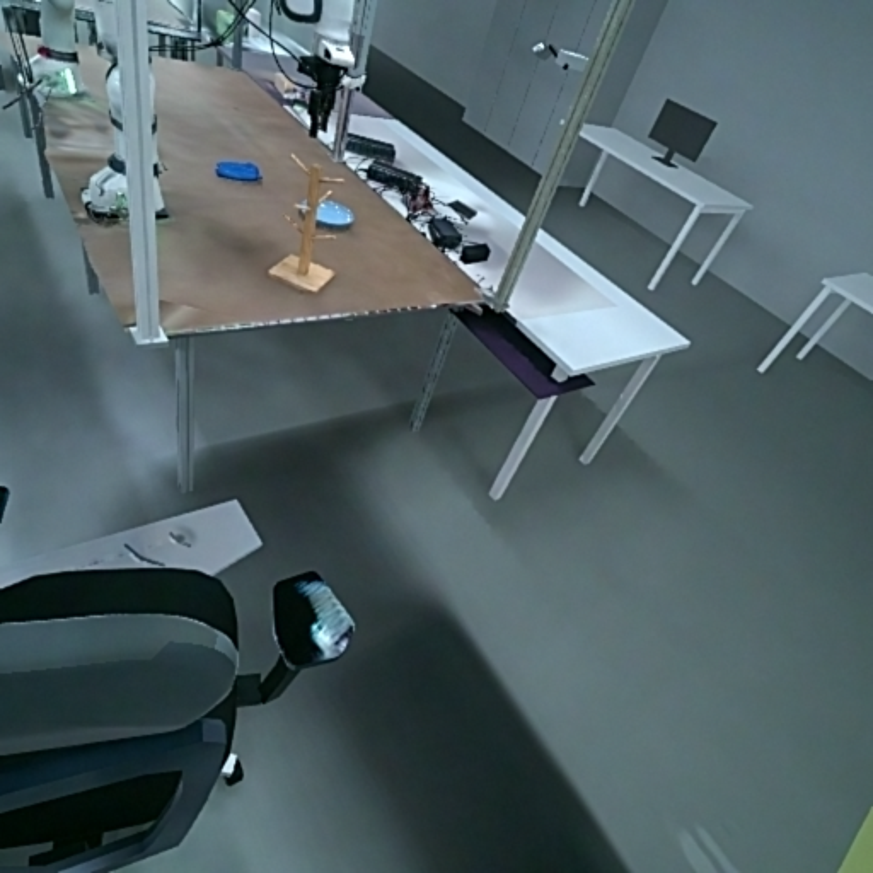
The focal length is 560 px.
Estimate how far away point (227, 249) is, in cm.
176.0
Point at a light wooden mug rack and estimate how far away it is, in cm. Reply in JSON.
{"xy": [302, 271], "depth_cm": 174.8}
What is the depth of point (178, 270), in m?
1.60
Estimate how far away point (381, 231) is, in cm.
218.8
